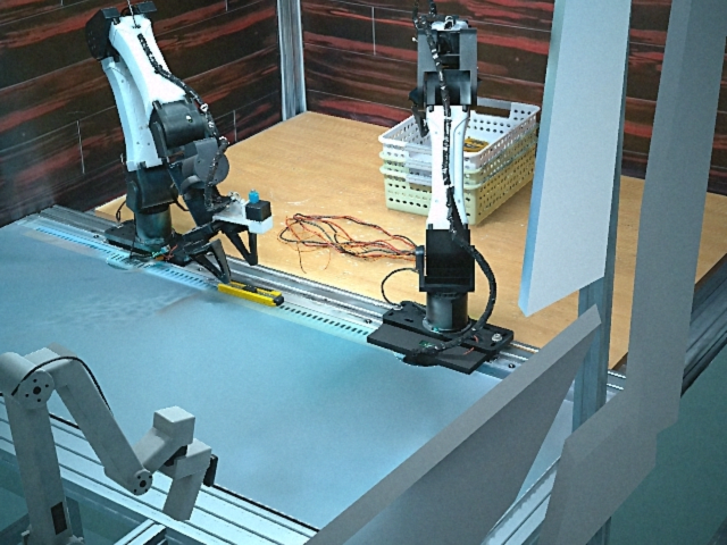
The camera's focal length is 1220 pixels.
Query: What's the z-distance of the green basket located at (495, 201) from the camera? Use cm. Answer in JSON.
Result: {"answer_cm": 227}
Query: Report the depth value at the surface at (132, 137). Use cm. Answer in JSON.
Result: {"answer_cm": 207}
Query: What depth does the camera see the white basket located at (492, 139) at? Use cm. Answer in JSON.
Result: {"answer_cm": 244}
Query: Please identify which of the surface at (319, 8) and the surface at (97, 326) is nearest the camera. Answer in JSON.
Result: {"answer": "surface at (97, 326)"}
Query: I'd like to know which is nearer the camera: the surface at (195, 133) or the surface at (642, 3). Answer in JSON.
Result: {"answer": "surface at (195, 133)"}
Query: Estimate the distance between the camera and the surface at (393, 228). Use cm. Answer in JSON.
Result: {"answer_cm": 223}
